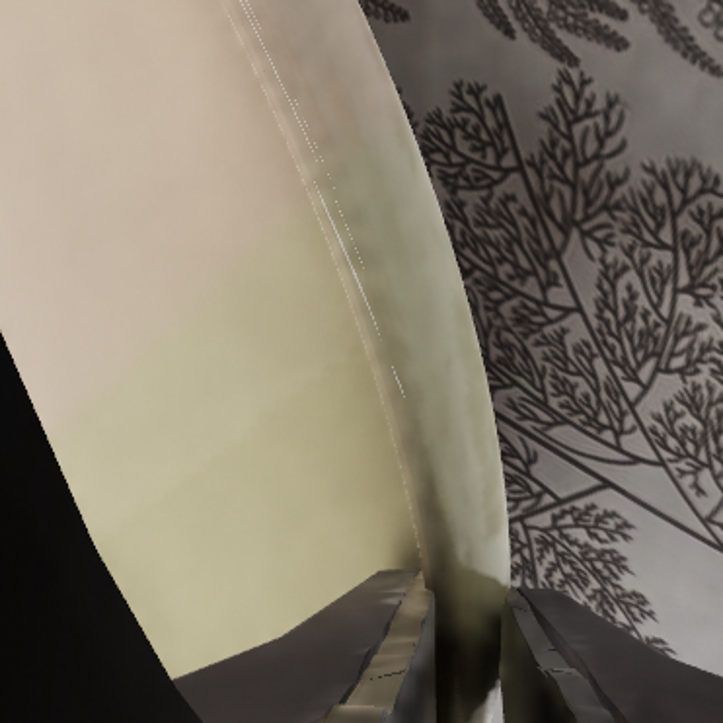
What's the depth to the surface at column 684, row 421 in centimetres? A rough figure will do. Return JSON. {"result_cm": 17}
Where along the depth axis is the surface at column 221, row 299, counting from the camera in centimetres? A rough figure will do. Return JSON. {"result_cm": 12}
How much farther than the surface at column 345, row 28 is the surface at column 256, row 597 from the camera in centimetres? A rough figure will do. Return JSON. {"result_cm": 6}
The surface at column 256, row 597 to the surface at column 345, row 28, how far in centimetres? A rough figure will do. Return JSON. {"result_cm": 8}
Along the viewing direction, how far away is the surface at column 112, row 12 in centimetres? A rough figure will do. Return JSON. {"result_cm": 11}
